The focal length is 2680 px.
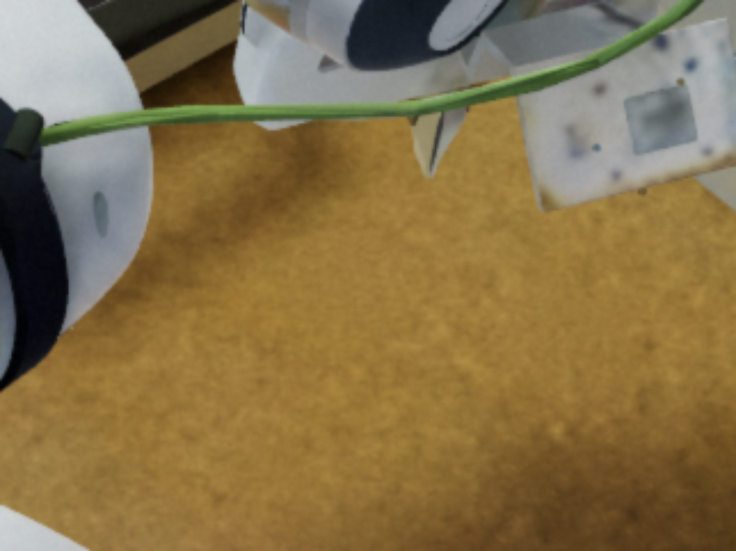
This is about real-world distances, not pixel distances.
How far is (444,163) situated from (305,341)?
158 millimetres

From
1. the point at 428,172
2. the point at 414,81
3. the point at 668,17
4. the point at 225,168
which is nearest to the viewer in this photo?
the point at 668,17

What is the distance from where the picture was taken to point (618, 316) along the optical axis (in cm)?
149.5

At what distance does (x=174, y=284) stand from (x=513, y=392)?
20.2 centimetres

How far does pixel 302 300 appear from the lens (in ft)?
4.918

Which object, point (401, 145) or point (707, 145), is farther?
point (401, 145)

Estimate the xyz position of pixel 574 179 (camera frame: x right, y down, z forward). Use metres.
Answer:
(0.086, -0.040, 1.119)

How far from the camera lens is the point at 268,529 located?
1.396m

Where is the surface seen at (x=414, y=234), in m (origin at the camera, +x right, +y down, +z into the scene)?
(0.027, -0.023, 1.533)

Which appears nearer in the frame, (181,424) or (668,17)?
(668,17)

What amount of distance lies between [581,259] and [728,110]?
1.278 ft

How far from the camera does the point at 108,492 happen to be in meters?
1.409

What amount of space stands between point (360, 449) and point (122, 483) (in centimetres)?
12.8

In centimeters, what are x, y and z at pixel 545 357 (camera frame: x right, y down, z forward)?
(9.7, 4.5, 147.4)

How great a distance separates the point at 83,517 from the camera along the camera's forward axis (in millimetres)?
1399

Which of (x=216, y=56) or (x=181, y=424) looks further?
(x=216, y=56)

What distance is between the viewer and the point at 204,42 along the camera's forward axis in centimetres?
159.8

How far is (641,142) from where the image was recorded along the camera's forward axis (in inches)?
44.36

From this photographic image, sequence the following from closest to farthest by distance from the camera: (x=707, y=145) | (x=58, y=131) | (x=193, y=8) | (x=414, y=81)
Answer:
1. (x=58, y=131)
2. (x=707, y=145)
3. (x=414, y=81)
4. (x=193, y=8)

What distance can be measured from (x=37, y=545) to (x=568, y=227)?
497 millimetres

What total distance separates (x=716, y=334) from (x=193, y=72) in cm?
36.0

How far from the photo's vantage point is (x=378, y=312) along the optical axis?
1.494 metres

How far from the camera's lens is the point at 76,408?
4.745 feet
